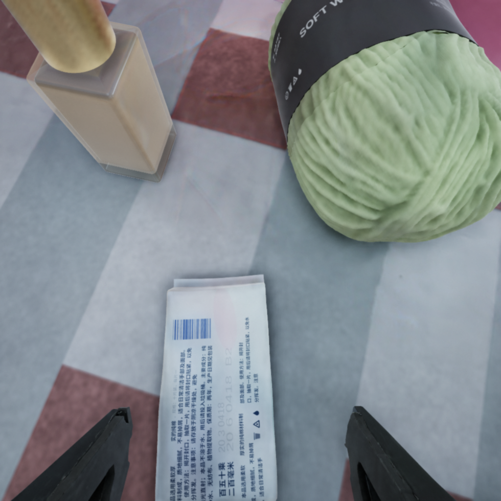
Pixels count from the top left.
> How far do I shift left or right to line up with the spot at pixel (451, 120)? Tell me briefly.
Maybe 7cm to the right.
> how much further forward from the gripper tips to the spot at pixel (386, 228)
Tell me briefly.
About 5cm.
> How far to the side of the end effector does the spot at pixel (400, 30) lie? Tell me briefly.
Roughly 5cm to the right.
> left/right + up/down from the gripper's centerline to the spot at pixel (386, 228)
Tell me briefly.
The offset is 6cm to the right and 5cm up.
> how much distance between gripper fingers and the white tissue pack seen at (224, 409)
Tell me briefly.
I'd put it at 2cm.
> Looking at this wrist-camera photo, should the end effector go up or down to be pointed right at the spot at pixel (451, 120)? Tell me briefly.
The gripper should go up.
> Need the vertical delta between the gripper's pointing axis and the spot at pixel (400, 30) in end-effector coordinates. Tell me briefly.
You need 11cm up.
> Forward distance along the tool axis, fingertips to the spot at pixel (400, 30)? Tell me briefly.
Something like 6cm.
